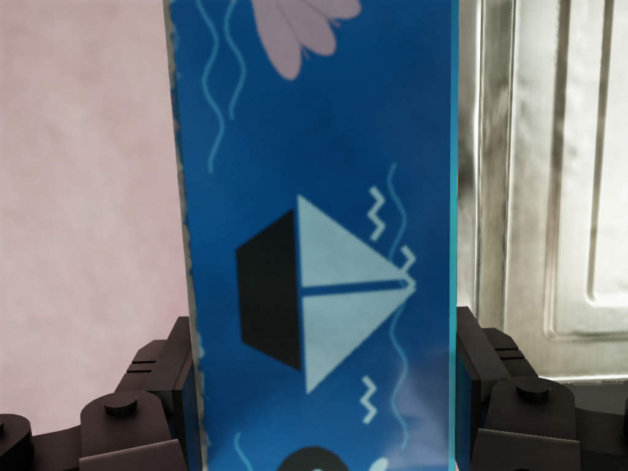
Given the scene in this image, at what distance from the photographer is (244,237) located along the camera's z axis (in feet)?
0.405

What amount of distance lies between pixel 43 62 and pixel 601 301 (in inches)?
7.00

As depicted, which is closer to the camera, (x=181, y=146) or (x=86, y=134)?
(x=181, y=146)

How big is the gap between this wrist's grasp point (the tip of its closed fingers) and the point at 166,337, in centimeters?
8.9

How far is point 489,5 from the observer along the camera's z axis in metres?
0.187

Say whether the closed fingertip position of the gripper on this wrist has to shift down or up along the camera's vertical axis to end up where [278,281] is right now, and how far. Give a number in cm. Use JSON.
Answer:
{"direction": "up", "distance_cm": 1.9}

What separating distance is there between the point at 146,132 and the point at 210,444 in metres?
0.106

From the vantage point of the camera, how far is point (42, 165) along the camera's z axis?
0.696 feet

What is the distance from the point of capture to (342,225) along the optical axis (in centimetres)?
12.3

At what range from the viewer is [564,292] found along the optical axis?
22.0 centimetres

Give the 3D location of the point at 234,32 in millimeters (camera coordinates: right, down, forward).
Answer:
(-13, -32, 115)

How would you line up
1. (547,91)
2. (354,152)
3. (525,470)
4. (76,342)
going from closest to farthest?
1. (525,470)
2. (354,152)
3. (547,91)
4. (76,342)

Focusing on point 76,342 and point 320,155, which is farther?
point 76,342

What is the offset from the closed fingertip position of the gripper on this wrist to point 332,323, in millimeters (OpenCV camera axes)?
(1, -11, -25)

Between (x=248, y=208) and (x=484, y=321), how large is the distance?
112 millimetres

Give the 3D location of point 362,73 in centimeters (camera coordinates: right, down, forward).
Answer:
(0.8, -2.6, 11.7)

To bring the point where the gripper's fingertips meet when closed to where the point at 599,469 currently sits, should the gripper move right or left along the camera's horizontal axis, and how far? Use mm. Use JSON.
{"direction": "right", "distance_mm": 38}

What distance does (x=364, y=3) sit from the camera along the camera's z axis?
0.375ft

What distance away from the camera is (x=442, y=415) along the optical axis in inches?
5.21

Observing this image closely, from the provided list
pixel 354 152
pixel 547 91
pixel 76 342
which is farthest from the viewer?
pixel 76 342

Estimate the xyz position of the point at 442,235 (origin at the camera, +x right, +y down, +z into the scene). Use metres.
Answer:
(0.022, 0.000, 0.124)

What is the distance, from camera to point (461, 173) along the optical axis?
0.196 meters

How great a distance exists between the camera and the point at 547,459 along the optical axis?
0.084 meters

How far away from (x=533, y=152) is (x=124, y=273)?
12.6cm

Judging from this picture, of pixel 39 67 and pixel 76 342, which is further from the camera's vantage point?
pixel 76 342

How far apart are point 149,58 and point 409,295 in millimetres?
117
